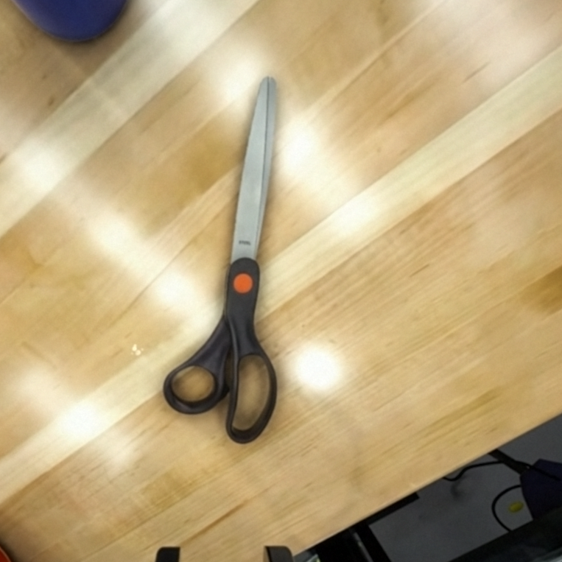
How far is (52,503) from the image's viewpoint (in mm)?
142

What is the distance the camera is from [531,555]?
31.4cm

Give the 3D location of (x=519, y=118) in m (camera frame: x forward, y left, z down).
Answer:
(0.219, -0.113, -0.074)

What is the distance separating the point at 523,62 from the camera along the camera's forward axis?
8.58 inches

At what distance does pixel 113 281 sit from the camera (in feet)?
0.521

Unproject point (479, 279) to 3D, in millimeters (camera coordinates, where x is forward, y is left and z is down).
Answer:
(219, -109, 8)

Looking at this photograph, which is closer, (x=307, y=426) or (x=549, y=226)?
(x=307, y=426)

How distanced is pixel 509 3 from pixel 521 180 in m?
0.082

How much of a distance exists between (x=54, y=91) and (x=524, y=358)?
32.0 cm

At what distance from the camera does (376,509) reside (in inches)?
8.22

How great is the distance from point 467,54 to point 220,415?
0.771 ft

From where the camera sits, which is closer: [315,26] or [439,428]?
[315,26]

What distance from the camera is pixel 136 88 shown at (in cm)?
16.5

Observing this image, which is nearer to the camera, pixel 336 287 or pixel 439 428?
pixel 336 287

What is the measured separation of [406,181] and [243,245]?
0.319 ft

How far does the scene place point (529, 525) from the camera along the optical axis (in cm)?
34.2

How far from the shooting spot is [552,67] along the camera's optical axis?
222 mm
